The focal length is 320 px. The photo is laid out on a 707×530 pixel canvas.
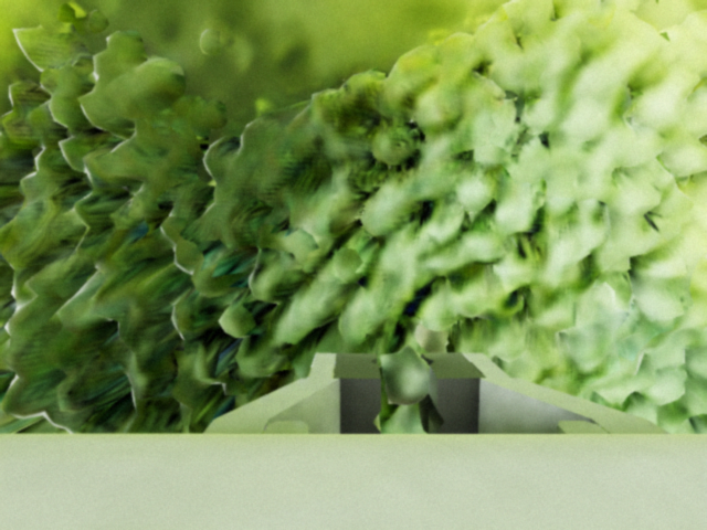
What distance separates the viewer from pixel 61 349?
94 millimetres

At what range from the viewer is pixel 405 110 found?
10.3 cm

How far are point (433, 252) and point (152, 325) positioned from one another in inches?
3.48

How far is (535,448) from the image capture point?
28 millimetres

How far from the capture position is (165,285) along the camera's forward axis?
0.327 feet

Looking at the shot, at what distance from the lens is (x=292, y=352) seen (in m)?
0.097

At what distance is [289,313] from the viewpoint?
95 mm

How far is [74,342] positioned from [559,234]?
0.491 ft

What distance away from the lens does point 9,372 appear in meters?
0.095

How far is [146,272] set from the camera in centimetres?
10.3

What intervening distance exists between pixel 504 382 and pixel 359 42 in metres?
0.110

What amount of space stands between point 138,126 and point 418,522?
4.93 inches

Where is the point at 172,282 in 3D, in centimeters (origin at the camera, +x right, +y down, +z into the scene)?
(-5.7, 0.5, 10.2)

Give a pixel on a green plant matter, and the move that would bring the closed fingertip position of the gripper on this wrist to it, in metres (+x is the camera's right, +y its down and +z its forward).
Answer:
[397,369], offset (-0.001, -0.006, -0.010)

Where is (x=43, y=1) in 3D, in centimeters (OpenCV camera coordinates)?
(-10.0, -8.5, 10.4)
